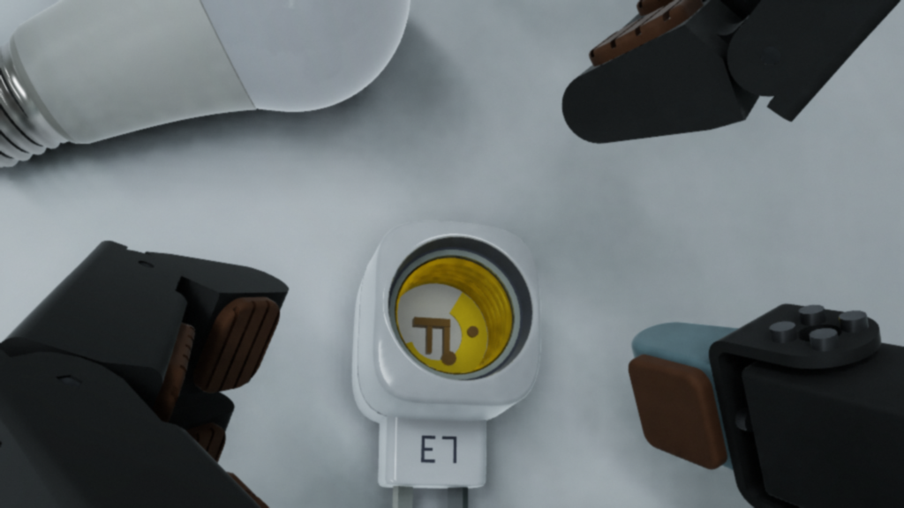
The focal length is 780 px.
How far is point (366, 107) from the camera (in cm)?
22.5
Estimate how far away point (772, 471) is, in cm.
12.5
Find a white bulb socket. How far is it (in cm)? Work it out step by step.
Pixel: (434, 369)
Endpoints: (446, 221), (446, 488)
Size in pixels = 488 - 221 = 267 px
True size: about 6.1 cm
Depth = focal length * true size / size in pixels = 780 * 6.1 / 267 = 17.8 cm
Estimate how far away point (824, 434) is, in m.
0.113
